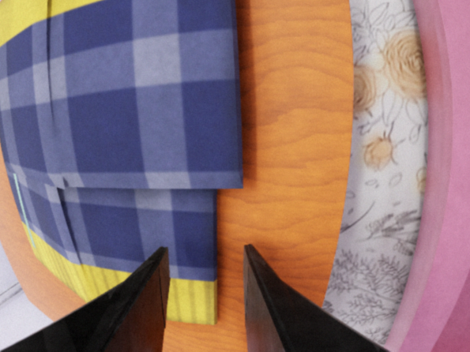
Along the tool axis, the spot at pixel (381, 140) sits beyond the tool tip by 4.5 centimeters.
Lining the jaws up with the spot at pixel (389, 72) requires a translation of 9.7 centimeters right and 9.0 centimeters up.
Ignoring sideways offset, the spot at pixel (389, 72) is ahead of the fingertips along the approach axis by 3.5 centimeters.
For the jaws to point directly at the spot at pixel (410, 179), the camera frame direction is up.
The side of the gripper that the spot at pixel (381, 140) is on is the right.
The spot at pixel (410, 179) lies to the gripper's right.
